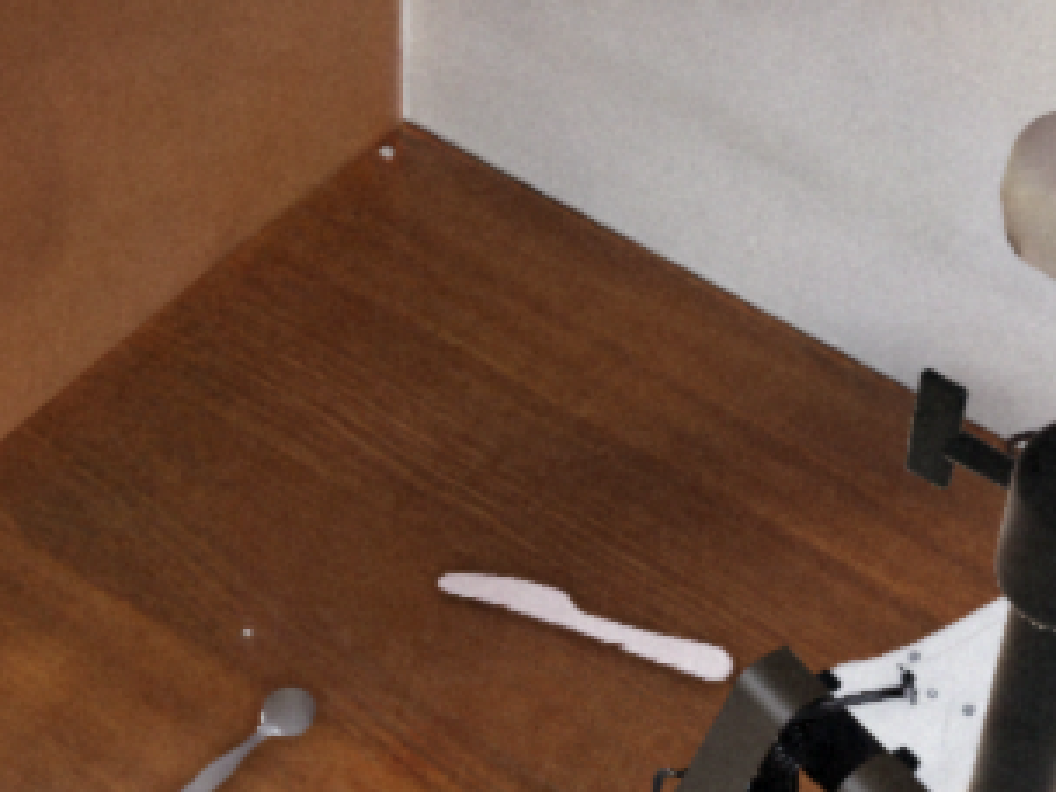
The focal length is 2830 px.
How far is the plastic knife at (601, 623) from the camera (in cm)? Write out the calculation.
Physical size ≈ 17.2 cm
Opposite edges: (451, 573), (732, 668)
Apparent size = √((732 - 451)² + (668 - 573)²) = 297 px
Distance = focal length × physical size / apparent size = 2830 × 17.2 / 297 = 163.9 cm
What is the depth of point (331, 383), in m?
1.701
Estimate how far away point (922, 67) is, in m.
1.574
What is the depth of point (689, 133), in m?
1.713
